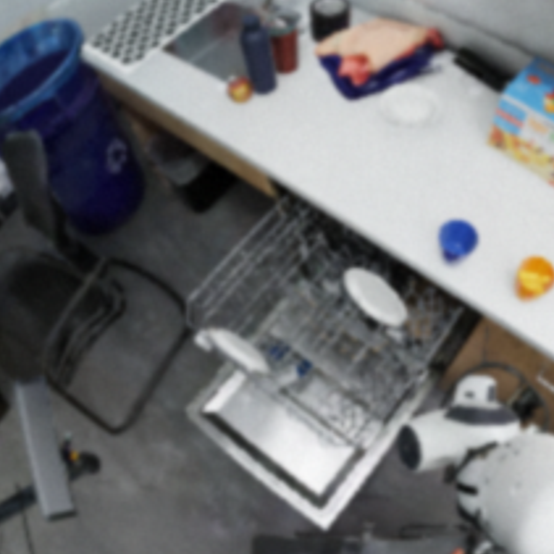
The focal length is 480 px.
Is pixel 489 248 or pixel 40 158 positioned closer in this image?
pixel 489 248

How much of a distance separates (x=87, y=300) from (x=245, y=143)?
0.771 metres

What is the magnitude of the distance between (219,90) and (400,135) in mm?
500

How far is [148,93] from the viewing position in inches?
49.77

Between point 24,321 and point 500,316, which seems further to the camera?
point 24,321

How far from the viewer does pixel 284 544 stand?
0.867 meters

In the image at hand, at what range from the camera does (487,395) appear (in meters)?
0.689

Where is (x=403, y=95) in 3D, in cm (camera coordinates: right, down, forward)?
(30.3, -45.7, 112.0)

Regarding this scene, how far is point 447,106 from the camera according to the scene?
1091mm

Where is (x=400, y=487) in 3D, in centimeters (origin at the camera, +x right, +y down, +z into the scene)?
(40.3, 73.3, 152.5)

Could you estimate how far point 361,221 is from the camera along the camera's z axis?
0.983 m

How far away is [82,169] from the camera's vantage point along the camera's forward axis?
1762 millimetres

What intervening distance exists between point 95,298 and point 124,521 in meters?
0.845

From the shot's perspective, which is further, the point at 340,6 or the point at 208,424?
the point at 208,424

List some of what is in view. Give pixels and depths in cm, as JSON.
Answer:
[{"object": "cabinet drawer", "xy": [534, 363], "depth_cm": 91.6}, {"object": "black chair", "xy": [22, 337], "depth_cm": 148.7}, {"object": "dark blue bottle", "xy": [255, 43], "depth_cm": 103.4}]

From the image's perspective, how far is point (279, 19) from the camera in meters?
1.107

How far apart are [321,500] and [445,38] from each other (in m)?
1.401

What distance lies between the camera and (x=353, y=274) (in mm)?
1099
